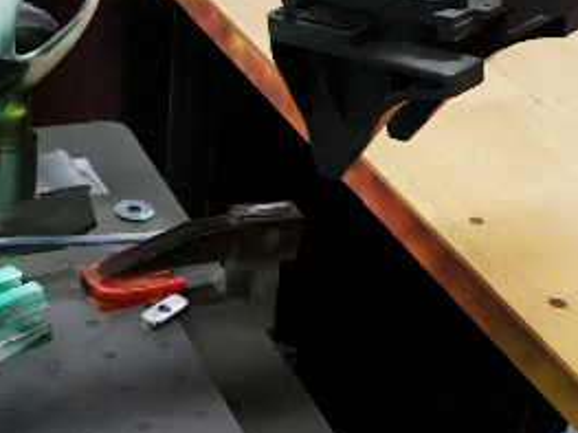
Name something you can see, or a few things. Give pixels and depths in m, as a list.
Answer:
- metal slide nut (165, 315): 0.647 m

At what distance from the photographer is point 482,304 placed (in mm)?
703

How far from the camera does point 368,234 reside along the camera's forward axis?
5.062ft

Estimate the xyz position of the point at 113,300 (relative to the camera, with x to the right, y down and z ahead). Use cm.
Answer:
(-8.1, 3.9, 65.1)

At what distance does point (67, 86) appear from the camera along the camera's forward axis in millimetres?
1286

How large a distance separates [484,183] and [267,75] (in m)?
0.190

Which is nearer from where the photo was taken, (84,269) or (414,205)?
(84,269)

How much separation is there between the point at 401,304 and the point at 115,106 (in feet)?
1.533

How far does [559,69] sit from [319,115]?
0.355m

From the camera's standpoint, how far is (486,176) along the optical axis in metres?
0.790

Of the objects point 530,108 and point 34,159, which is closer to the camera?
point 34,159

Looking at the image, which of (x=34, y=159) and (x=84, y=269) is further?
(x=34, y=159)

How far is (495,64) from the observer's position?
92.5 centimetres

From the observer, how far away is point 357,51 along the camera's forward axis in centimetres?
55.9

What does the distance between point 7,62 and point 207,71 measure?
1.768 ft

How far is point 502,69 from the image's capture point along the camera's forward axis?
919mm

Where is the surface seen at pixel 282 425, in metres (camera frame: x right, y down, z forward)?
(-0.003, 0.092, 0.615)

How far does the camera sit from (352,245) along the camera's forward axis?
1.540 metres
